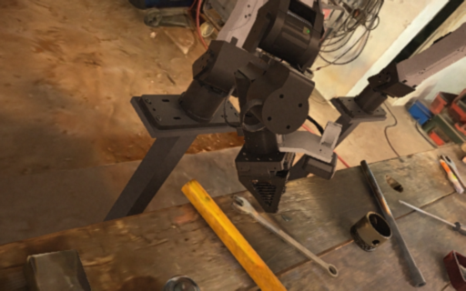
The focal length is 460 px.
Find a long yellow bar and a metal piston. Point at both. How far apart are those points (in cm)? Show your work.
Long yellow bar: pixel (240, 244), depth ≈ 60.3 cm
Metal piston: pixel (369, 239), depth ≈ 77.6 cm
Gap in the image plane ≈ 22.5 cm
Depth gap = 77.6 − 60.3 = 17.3 cm
Distance = √(gap in the image plane² + depth gap²) = √(22.5² + 17.3²) = 28.4 cm
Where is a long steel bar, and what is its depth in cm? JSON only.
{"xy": [413, 270], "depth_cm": 80.9}
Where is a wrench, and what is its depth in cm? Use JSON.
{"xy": [320, 263], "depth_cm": 69.6}
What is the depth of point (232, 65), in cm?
68.3
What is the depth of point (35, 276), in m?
0.425
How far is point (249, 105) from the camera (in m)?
0.505
